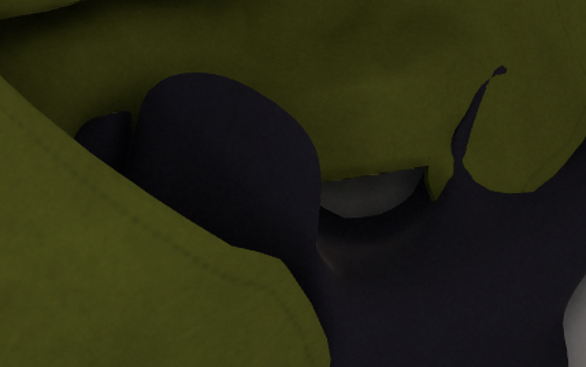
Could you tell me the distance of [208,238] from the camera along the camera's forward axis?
489 mm

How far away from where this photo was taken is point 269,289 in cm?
51.2

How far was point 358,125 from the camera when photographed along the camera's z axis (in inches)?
24.27

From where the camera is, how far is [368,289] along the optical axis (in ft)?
1.878

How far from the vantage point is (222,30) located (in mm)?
614

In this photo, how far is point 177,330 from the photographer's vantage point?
1.649 feet

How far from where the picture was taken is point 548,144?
0.656 meters

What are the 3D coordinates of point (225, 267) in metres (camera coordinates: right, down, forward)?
(-0.021, 0.025, 0.496)

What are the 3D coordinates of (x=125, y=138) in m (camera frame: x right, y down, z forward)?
(-0.057, -0.015, 0.556)

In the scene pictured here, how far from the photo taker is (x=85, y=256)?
477 millimetres

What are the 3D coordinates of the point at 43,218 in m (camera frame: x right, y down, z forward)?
(-0.073, 0.010, 0.474)

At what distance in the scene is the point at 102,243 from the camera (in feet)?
1.561
